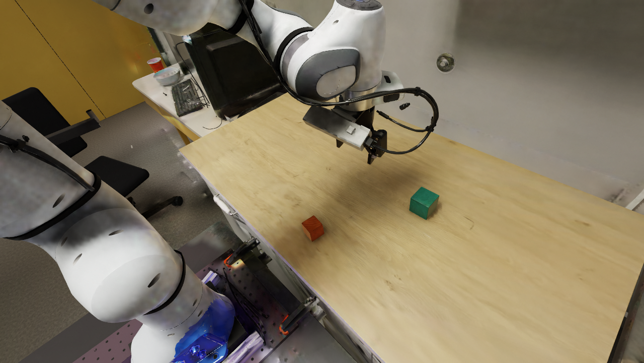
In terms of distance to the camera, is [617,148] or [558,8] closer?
[558,8]

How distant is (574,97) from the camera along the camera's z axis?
919mm

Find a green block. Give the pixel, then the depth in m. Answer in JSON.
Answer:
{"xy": [423, 201], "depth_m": 0.689}

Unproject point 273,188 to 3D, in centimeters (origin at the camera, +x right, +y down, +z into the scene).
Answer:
(-14.8, 2.1, 86.1)

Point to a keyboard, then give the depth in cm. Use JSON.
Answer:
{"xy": [189, 107], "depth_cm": 166.5}

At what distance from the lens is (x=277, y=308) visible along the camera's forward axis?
67.4 centimetres

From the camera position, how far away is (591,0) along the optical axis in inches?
30.41

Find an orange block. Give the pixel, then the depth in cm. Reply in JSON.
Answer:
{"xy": [314, 224], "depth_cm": 69.3}

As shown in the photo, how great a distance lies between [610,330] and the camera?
497mm

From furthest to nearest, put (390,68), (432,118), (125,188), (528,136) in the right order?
(125,188), (390,68), (528,136), (432,118)

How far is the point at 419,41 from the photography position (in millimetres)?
1183

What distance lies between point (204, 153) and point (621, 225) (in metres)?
1.196

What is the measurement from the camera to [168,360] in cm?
52.2

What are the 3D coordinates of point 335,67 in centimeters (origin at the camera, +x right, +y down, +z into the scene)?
(1.9, -16.5, 41.0)

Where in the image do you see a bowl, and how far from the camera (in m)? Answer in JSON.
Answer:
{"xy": [166, 75], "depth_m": 2.020}

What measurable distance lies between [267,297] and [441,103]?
109.3cm

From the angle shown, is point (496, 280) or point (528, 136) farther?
point (528, 136)

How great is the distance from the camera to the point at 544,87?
0.963 m

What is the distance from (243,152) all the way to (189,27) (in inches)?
28.66

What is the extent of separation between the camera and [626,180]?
0.947 metres

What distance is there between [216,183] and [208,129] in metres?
0.699
